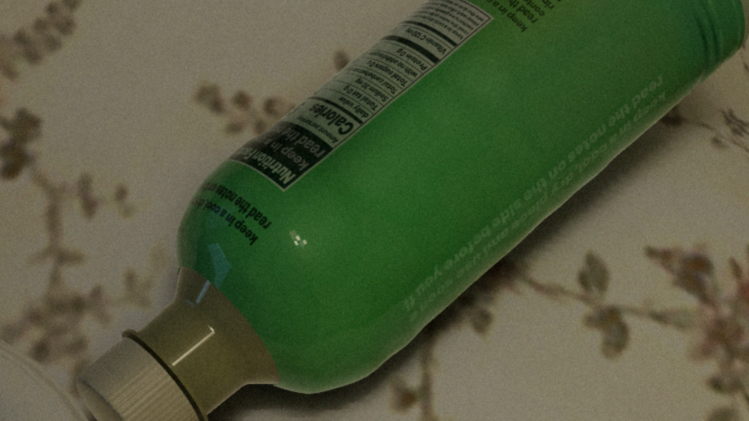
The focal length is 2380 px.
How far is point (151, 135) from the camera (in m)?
0.67
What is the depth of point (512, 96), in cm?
60.4
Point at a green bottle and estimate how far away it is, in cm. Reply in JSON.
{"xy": [390, 222], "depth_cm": 58.9}
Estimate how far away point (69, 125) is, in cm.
66.9
